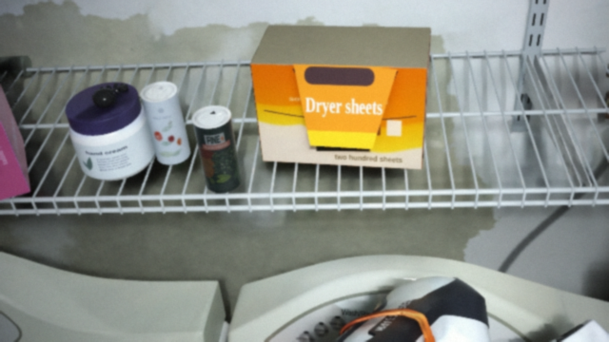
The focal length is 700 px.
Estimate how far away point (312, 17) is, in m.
1.00
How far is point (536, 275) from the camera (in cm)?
129.6
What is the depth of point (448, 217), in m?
1.22
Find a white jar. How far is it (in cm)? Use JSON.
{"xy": [134, 151], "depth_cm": 80.1}
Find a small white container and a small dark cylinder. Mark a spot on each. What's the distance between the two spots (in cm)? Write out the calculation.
Small white container: pixel (161, 118), depth ≈ 79.1 cm
Small dark cylinder: pixel (217, 174), depth ≈ 76.8 cm
Difference in the image plane ≈ 9.2 cm
Depth difference = 79.1 - 76.8 = 2.3 cm
Distance = sqrt(difference in the image plane^2 + depth difference^2) = sqrt(9.2^2 + 2.3^2) = 9.5 cm
